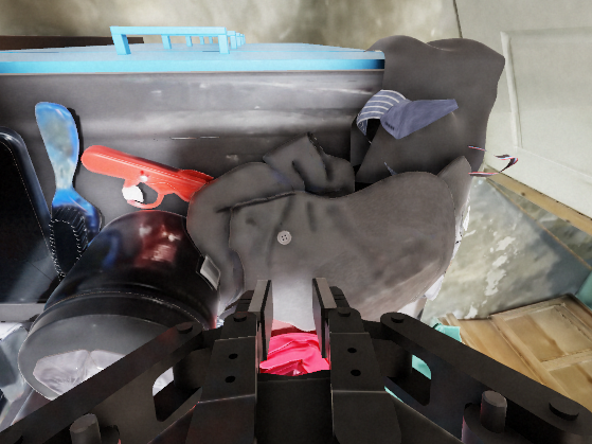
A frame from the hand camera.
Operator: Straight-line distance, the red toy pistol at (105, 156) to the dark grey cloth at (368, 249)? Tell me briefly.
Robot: ~0.220 metres
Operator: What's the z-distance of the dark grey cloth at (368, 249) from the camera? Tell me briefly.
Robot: Maybe 0.244 metres.
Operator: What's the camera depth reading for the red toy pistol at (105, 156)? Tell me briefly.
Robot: About 0.234 metres.
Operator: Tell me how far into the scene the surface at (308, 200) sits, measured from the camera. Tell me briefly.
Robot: The camera is 0.244 metres from the surface at (308, 200).
